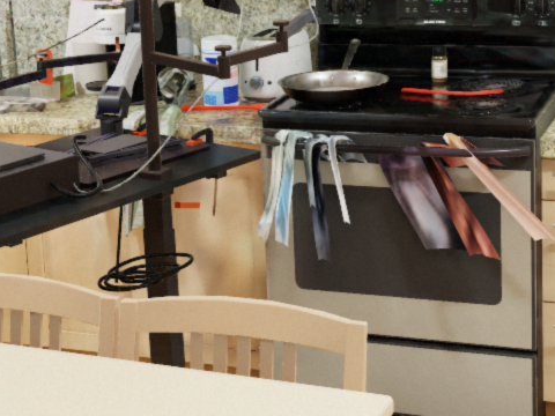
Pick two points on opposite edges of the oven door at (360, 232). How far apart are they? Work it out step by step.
True size ≈ 74.4 cm
Endpoints: (259, 226), (536, 245)
Apparent size = √((536 - 259)² + (245 - 226)²) = 278 px
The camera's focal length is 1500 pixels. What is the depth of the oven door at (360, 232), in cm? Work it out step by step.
Depth = focal length × true size / apparent size = 1500 × 74.4 / 278 = 401.4 cm
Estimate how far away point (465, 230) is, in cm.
394.5
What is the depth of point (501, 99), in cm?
413.6
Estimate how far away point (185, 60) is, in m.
3.587
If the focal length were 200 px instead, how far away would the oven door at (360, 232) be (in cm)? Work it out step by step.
Depth = focal length × true size / apparent size = 200 × 74.4 / 278 = 53.5 cm
